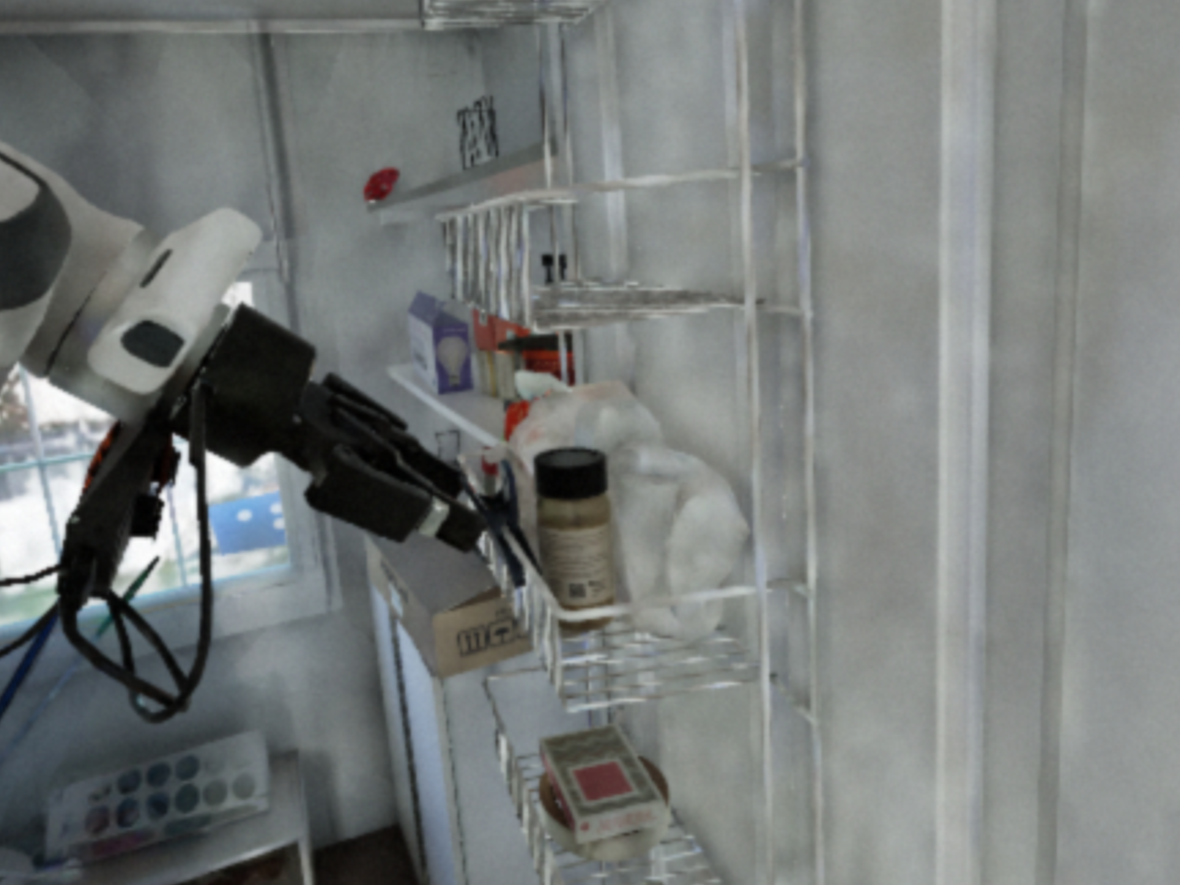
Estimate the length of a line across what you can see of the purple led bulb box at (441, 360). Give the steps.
True size ≈ 18.3 cm
Opposite edges: (435, 298), (445, 394)
Size in pixels = √((445 − 435)² + (394 − 298)²) = 97 px
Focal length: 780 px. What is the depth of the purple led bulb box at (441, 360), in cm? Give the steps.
Depth = focal length × true size ÷ size in pixels = 780 × 18.3 ÷ 97 = 147.2 cm
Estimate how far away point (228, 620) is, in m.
1.799
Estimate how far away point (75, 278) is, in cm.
33.8
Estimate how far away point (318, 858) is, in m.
1.929
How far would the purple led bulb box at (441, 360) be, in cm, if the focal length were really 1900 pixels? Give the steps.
Depth = focal length × true size ÷ size in pixels = 1900 × 18.3 ÷ 97 = 358.5 cm
